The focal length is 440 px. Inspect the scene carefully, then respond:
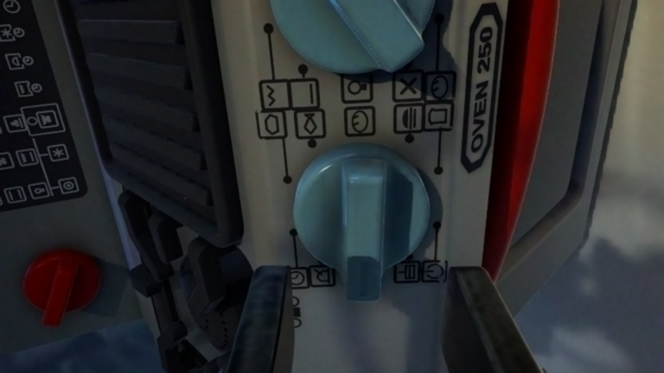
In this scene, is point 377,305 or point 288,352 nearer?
point 288,352

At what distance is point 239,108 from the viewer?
0.429ft

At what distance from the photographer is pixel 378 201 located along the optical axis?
0.11 metres

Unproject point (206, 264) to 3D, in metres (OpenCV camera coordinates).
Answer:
(-0.048, 0.030, 0.169)

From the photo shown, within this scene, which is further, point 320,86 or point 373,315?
point 373,315

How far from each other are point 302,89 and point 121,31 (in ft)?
0.28

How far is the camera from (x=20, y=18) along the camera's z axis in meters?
0.23

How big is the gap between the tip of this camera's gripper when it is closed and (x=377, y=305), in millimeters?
60

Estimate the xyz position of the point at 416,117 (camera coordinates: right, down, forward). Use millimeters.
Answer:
(24, -19, 125)

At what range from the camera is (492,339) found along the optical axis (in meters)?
0.07

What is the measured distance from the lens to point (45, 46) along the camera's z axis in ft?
0.78

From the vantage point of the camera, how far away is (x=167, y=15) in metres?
0.14

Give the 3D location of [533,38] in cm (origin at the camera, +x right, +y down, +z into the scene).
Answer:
(7.1, -5.2, 15.6)

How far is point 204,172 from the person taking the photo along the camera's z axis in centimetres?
15.6

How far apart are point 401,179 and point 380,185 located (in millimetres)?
17

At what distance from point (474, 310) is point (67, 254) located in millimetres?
277

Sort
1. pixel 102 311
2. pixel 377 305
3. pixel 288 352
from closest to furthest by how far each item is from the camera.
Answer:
pixel 288 352, pixel 377 305, pixel 102 311

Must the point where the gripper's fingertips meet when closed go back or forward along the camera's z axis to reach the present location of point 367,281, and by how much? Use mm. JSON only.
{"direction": "forward", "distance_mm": 25}

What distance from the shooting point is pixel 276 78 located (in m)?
0.12

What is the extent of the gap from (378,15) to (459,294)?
5.8 centimetres

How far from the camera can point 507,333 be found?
70 millimetres

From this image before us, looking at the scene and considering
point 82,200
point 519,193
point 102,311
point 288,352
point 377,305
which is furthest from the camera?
point 102,311

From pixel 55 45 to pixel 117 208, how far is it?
96mm

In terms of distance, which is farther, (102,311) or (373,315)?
(102,311)

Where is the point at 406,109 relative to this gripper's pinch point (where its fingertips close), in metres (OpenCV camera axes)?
(0.014, -0.046, 0.030)

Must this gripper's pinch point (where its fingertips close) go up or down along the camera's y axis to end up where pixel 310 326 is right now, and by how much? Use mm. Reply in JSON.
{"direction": "down", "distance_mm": 25}
